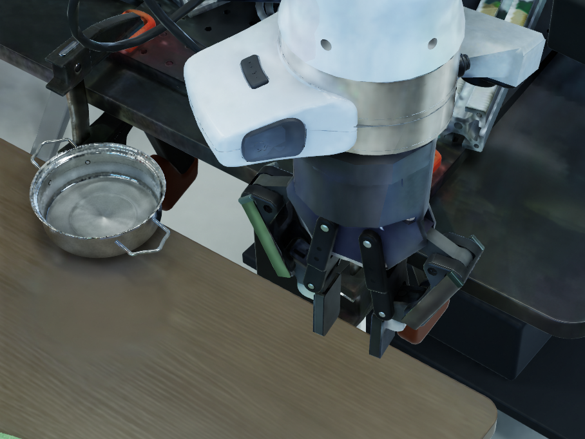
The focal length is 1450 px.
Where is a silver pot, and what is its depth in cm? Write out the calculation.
Location: (86, 190)
Edge pixels: (29, 197), (163, 197)
Size in the image = 163 - 29 = 134 px
True size: about 9.8 cm
Depth = focal length * true size / size in the image = 1450 * 9.8 / 134 = 106.0 cm
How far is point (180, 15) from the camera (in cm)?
83.7
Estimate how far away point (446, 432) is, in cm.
99.1
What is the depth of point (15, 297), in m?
1.047
